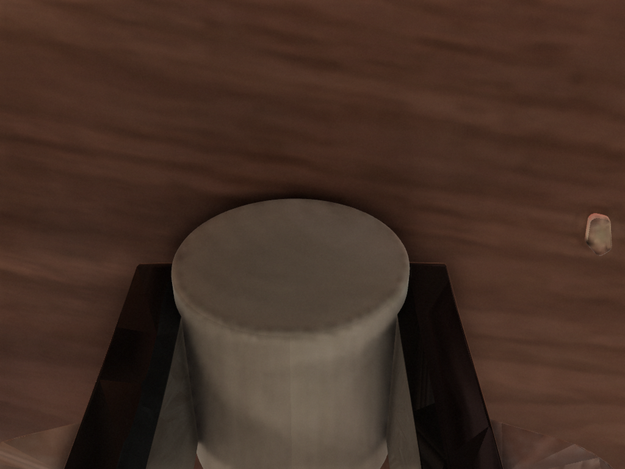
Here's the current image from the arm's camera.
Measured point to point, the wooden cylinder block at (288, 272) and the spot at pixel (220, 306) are 10 mm apart.
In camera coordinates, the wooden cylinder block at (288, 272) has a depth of 78 mm.
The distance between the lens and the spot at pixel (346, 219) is 87 mm.
